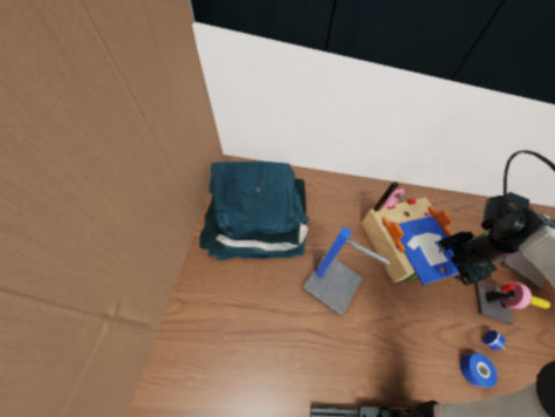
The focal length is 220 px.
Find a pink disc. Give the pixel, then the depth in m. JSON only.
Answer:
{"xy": [522, 300], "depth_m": 0.490}

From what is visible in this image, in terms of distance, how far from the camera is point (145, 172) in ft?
1.521

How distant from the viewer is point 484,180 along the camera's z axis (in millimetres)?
792

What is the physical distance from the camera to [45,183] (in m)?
0.294

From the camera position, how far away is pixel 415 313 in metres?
0.564

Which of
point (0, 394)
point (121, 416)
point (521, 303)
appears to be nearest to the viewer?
point (0, 394)

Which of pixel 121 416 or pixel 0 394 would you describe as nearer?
pixel 0 394

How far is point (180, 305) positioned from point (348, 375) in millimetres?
444

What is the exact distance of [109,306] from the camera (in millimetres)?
392

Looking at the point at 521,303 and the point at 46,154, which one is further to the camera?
the point at 521,303

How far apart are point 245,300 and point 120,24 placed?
563 mm

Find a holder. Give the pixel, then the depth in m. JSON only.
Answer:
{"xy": [492, 309], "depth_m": 0.558}

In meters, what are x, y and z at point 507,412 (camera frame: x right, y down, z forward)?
(0.295, 0.262, 0.222)

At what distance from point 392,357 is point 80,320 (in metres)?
0.632

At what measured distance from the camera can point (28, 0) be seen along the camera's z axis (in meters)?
0.277

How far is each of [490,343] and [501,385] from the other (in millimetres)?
101

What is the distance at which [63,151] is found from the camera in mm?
314

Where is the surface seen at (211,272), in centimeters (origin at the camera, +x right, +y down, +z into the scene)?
(-16.9, 18.2, 62.5)

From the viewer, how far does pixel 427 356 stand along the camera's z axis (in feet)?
1.641

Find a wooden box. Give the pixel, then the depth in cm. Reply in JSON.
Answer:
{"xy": [381, 236], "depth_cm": 64.2}

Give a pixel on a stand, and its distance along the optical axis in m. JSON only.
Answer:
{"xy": [337, 287], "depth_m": 0.591}

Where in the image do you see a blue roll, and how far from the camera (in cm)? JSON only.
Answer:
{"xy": [486, 376], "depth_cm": 44.5}

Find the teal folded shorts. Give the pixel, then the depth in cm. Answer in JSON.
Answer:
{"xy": [269, 205], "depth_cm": 64.8}
